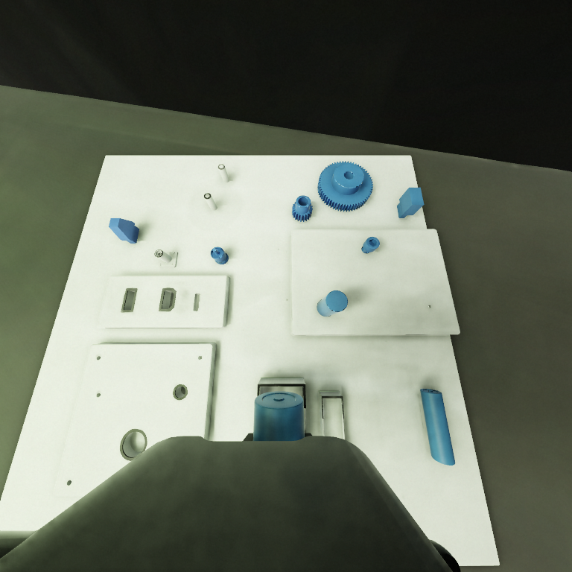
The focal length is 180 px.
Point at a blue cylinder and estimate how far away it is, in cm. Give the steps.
Location: (339, 301)
Edge pixels: (328, 293), (335, 313)
Size in pixels = sqrt((335 - 328)**2 + (313 - 293)**2) = 21 px
Real size ~ 1.6 cm
Distance = focal length * real size / size in pixels = 180 * 1.6 / 21 = 13.7 cm
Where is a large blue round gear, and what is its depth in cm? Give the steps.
Location: (349, 190)
Edge pixels: (318, 178), (370, 193)
Size in pixels = sqrt((370 - 318)**2 + (193 - 178)**2) = 54 px
Real size ~ 6.1 cm
Distance = focal length * real size / size in pixels = 180 * 6.1 / 54 = 20.3 cm
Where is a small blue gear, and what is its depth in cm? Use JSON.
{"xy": [302, 207], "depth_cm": 18.9}
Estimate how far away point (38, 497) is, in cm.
14.6
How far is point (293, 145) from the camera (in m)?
0.243
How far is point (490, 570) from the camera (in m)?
0.140
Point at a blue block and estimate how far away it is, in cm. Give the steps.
Location: (412, 199)
Edge pixels: (407, 188), (412, 215)
Size in pixels = sqrt((412 - 407)**2 + (215 - 188)**2) = 27 px
Real size ~ 2.8 cm
Distance = focal length * real size / size in pixels = 180 * 2.8 / 27 = 18.7 cm
